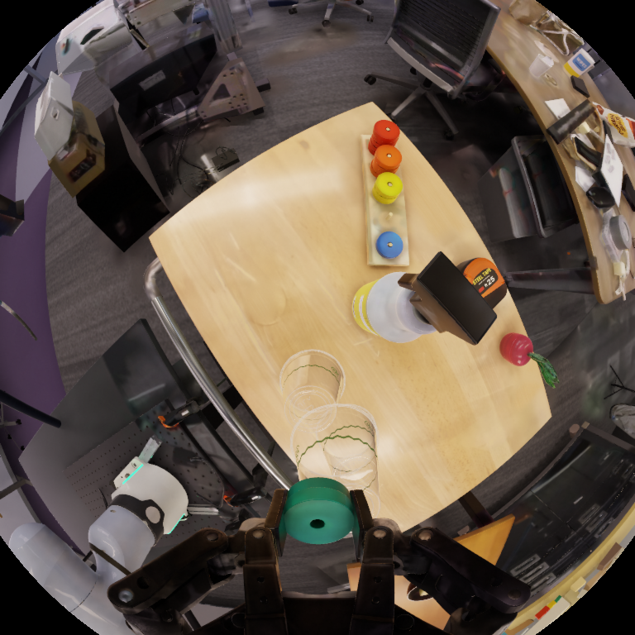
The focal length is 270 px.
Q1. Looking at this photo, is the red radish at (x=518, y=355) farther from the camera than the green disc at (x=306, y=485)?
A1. yes

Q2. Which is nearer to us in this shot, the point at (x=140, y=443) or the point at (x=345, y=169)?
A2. the point at (x=345, y=169)

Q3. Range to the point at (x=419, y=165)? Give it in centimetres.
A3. 35.8 centimeters

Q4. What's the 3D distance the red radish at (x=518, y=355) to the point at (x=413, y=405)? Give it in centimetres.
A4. 18.4 centimeters

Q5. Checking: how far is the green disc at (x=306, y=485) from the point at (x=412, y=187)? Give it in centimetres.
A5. 40.6 centimeters

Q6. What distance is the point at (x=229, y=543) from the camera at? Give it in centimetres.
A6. 7.8 centimeters

